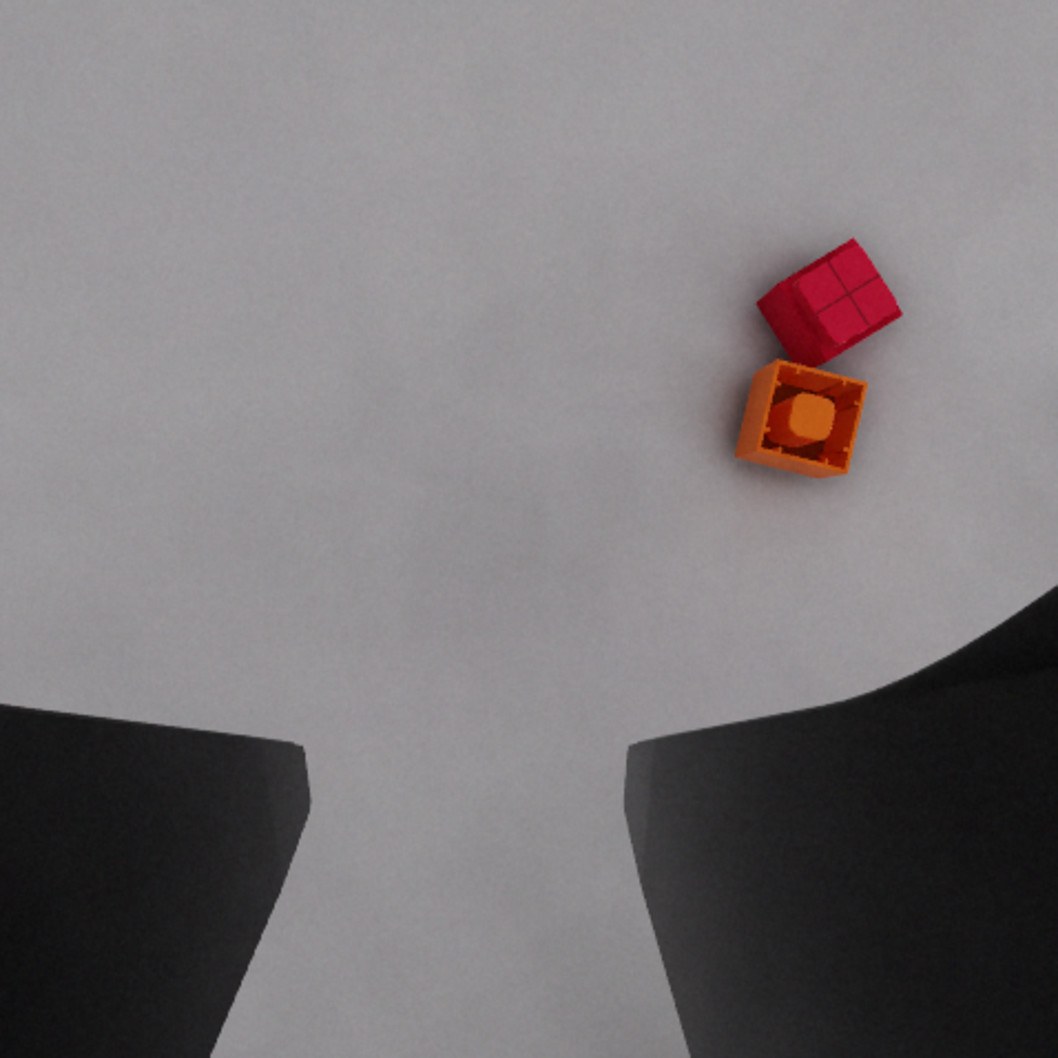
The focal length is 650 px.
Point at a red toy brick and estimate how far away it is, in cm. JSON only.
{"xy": [824, 297], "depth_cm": 22.0}
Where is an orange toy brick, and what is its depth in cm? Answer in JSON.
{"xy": [815, 415], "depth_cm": 21.8}
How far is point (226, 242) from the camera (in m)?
0.241
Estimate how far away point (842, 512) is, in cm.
24.1
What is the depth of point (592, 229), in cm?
24.4
